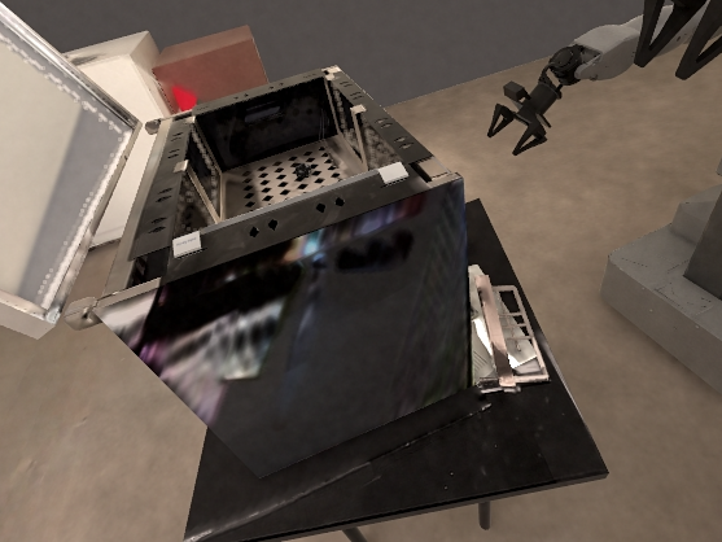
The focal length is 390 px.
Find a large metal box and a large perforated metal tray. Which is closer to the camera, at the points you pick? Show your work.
Large metal box: pixel (337, 280), depth ≈ 39.6 cm
Large perforated metal tray: pixel (350, 167), depth ≈ 66.0 cm
Comparison: 39.6 < 66.0
Closer: large metal box
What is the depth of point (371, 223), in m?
0.369
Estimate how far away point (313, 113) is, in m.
0.744
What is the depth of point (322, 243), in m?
0.364
